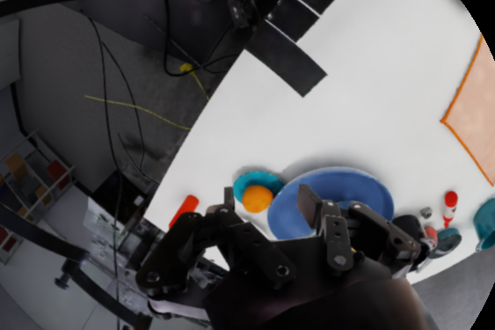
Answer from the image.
Input: How wide must the gripper open to fit around the orange rounded toy @ x=253, y=203? Measure in cm. Answer in JSON.
Output: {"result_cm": 4.9}
Input: Please compute the straight-line distance between the red bottle @ x=447, y=202 and the orange rounded toy @ x=253, y=203. Measure in cm. Answer in JSON.
Output: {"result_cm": 40.3}
Input: How far does the orange rounded toy @ x=253, y=203 lie from the point of view of this shot? Measure in cm. Answer in JSON.
Output: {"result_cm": 34.3}
